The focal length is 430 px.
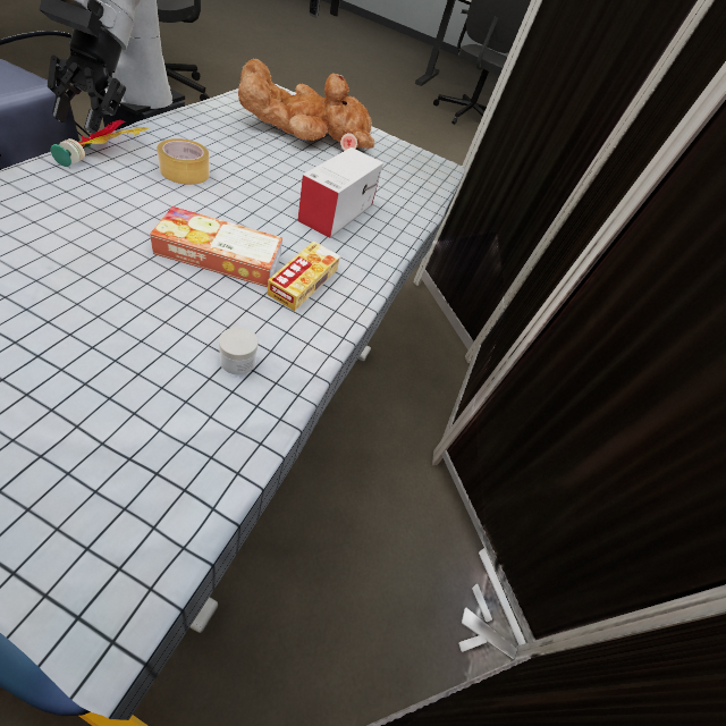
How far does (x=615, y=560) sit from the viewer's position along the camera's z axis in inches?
33.47

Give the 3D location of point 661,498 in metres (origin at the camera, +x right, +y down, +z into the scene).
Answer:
(0.527, 0.239, 0.751)

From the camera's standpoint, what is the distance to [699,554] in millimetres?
705

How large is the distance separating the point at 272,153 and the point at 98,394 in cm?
76.3

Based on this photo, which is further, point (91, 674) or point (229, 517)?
point (229, 517)

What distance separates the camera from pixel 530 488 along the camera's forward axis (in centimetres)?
104.6

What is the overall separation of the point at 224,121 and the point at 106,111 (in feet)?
1.184

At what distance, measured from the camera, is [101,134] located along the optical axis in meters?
0.879

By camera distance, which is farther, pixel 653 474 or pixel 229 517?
pixel 653 474

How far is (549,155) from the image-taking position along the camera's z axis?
1.317 meters

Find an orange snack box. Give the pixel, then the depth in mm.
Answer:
(214,255), 707 mm

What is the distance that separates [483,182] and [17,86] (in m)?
1.366

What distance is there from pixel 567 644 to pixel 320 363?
33.99 inches

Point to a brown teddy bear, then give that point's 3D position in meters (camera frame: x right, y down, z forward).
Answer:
(342, 110), at (-0.053, -0.637, 1.075)

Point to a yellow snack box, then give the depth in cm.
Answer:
[309,260], 76.2 cm

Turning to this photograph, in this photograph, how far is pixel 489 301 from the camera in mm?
1654

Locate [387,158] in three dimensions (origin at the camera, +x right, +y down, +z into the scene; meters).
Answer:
(0.068, -0.573, 1.191)

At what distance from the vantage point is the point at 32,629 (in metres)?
0.384

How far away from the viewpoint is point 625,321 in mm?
774

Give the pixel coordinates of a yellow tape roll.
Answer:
(188, 153)

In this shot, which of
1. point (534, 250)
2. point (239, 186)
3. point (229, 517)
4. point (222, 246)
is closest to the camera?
point (229, 517)
